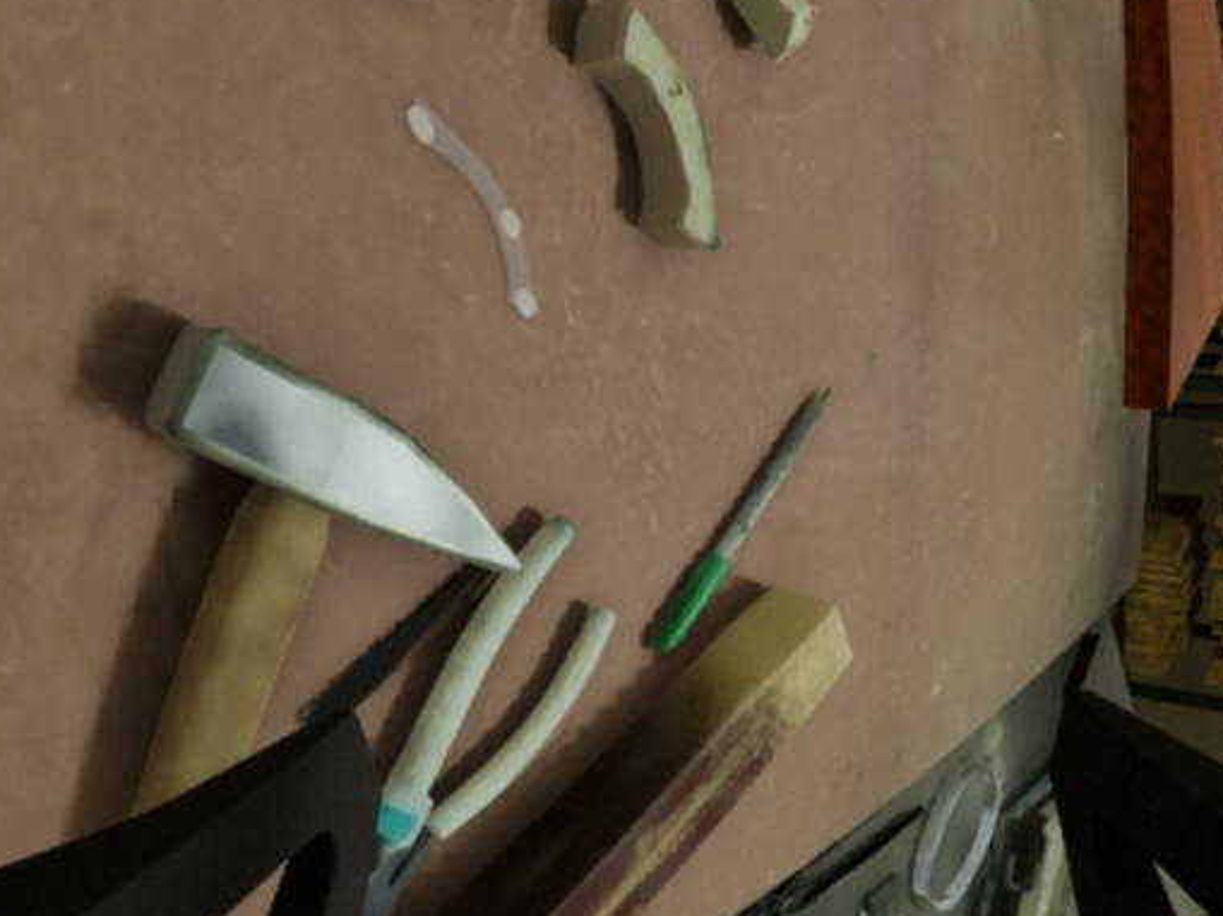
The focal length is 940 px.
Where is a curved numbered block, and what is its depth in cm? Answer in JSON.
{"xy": [609, 22], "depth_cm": 29.6}
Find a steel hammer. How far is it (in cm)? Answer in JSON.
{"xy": [323, 453], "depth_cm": 21.4}
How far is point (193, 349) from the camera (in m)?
0.194
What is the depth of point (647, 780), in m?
0.308
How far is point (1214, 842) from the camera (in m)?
0.061
